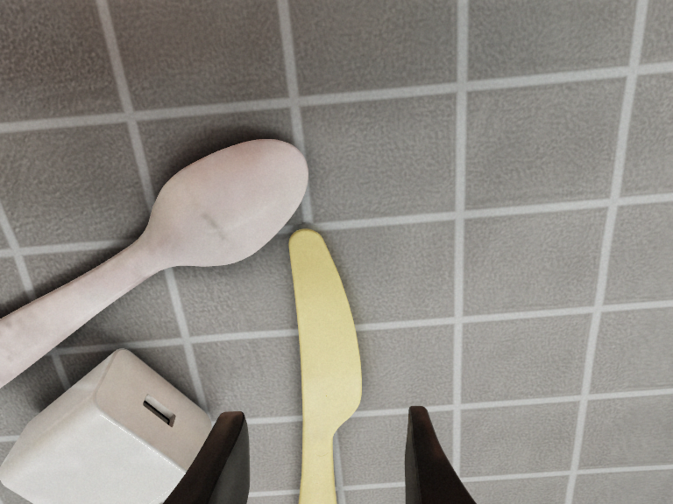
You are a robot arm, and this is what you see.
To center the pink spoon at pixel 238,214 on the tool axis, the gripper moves 1 inch to the left and 2 inches up.
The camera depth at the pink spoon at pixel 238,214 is 6 inches.
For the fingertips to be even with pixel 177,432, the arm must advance 1 inch.
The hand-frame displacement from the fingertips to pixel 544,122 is 2 inches to the right, 3 inches up and 2 inches forward.
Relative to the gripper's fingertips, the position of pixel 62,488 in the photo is lower.
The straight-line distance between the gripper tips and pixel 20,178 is 5 inches.
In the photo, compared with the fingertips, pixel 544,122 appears higher.
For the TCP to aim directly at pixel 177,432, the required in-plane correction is 2 inches to the left and 1 inch down.
